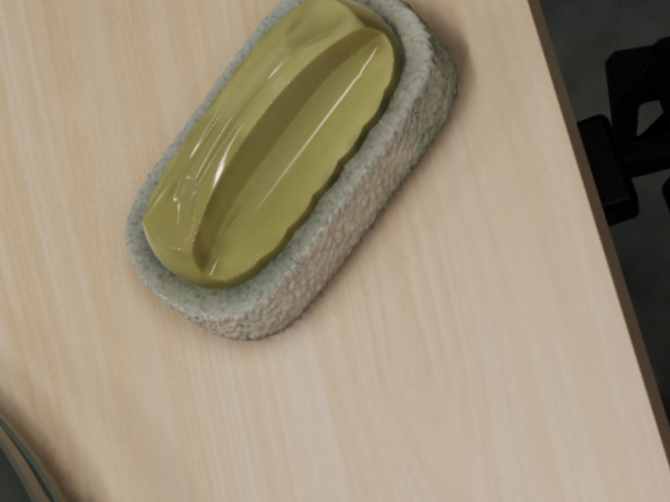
(1) How much distance separates the camera from the surface at 352,53? (Unit: inches)
Solution: 34.2 inches
(2) How much distance separates the camera from the surface at 41,49? (Unit: inches)
Solution: 38.6 inches
(3) How much distance separates the camera from the olive green sponge at 269,132? (Unit: inches)
Solution: 33.9 inches
(4) How much distance separates the camera from the surface at 222,163? (Unit: inches)
Solution: 33.7 inches
(5) How much distance separates the camera from the surface at 140,157? (Unit: inches)
Solution: 36.9 inches
